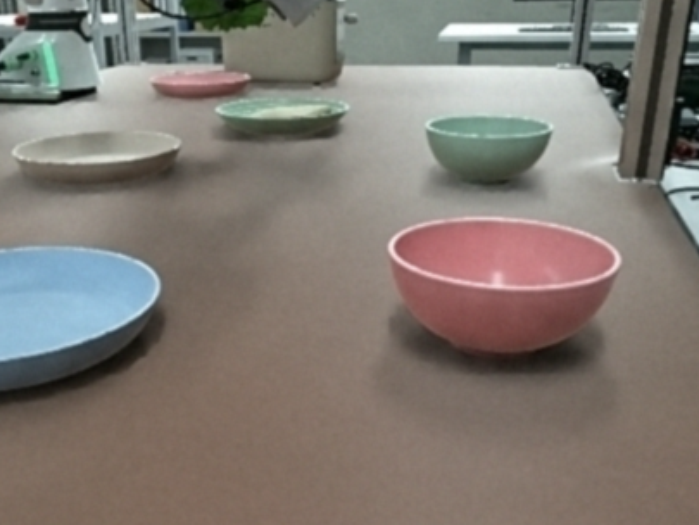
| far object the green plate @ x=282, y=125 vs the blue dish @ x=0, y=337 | green plate |
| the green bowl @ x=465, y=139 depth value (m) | 0.857 |
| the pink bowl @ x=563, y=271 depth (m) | 0.540 |
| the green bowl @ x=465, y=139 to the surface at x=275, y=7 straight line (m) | 0.237 |
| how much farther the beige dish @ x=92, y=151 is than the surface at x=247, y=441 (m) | 0.644 |
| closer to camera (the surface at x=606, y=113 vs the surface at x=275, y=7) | surface at x=275, y=7 |
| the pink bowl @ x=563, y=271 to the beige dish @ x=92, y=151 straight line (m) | 0.706 |
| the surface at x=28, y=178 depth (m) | 0.931 |
